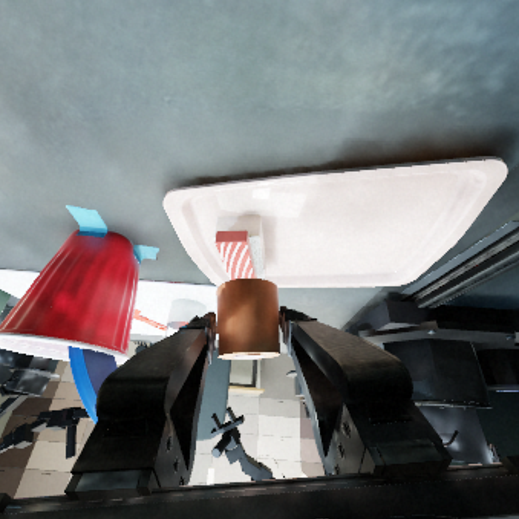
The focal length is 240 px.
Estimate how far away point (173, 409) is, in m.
0.100
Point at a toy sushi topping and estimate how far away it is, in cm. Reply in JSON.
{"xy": [236, 251], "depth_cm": 18.1}
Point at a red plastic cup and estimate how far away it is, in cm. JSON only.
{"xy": [80, 294], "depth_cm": 18.4}
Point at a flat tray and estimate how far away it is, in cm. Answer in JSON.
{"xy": [320, 250], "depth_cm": 22.5}
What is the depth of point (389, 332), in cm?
29.4
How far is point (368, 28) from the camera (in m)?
0.097
